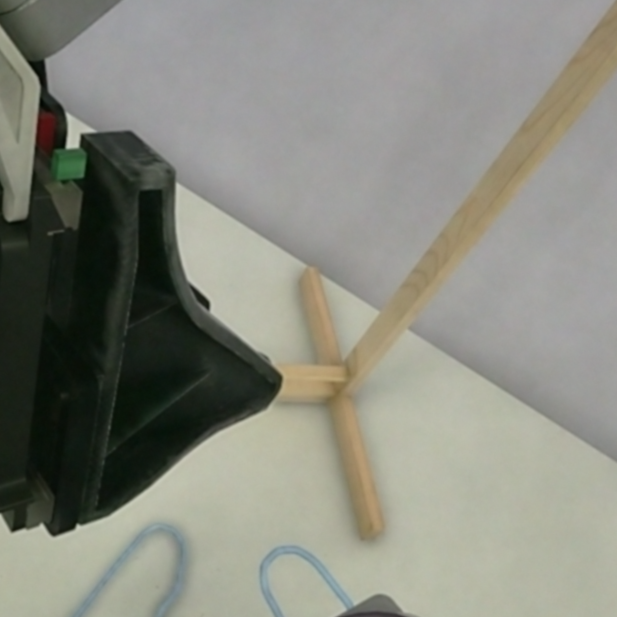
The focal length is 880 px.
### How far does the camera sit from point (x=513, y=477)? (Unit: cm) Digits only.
84.3

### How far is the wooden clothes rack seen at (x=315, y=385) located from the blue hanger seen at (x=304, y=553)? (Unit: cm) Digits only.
30.2

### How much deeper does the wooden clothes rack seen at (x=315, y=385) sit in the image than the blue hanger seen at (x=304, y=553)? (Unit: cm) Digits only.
29.4

